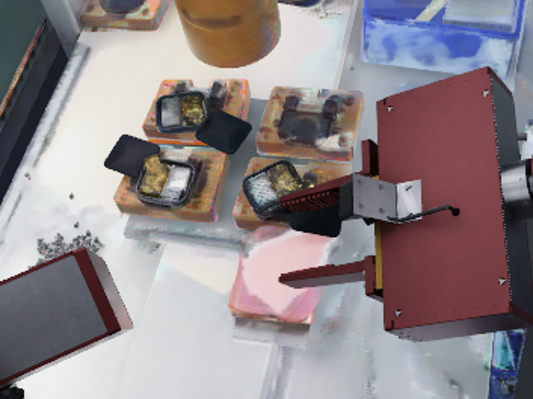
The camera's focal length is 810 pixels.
the orange jig near (x=307, y=118) breadth:
8.8 cm.
the orange jig near (x=307, y=118) depth (from camera):
71.2 cm.
